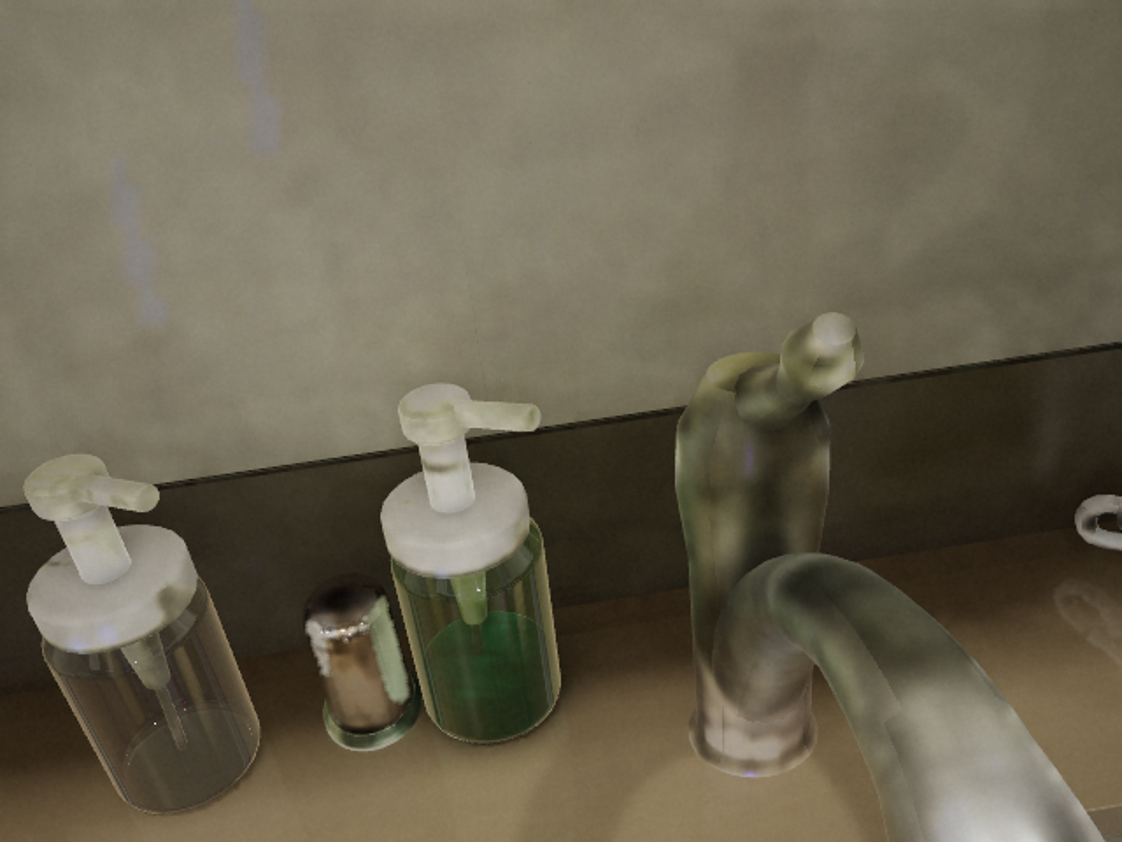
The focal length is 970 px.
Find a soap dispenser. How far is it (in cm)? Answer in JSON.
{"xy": [493, 606], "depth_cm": 37.8}
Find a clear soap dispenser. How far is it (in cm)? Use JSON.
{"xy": [118, 667], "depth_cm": 35.9}
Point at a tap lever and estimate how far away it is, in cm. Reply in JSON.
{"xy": [784, 399], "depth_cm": 28.2}
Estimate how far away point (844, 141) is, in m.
0.382
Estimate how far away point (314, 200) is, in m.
0.368
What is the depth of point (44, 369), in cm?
39.1
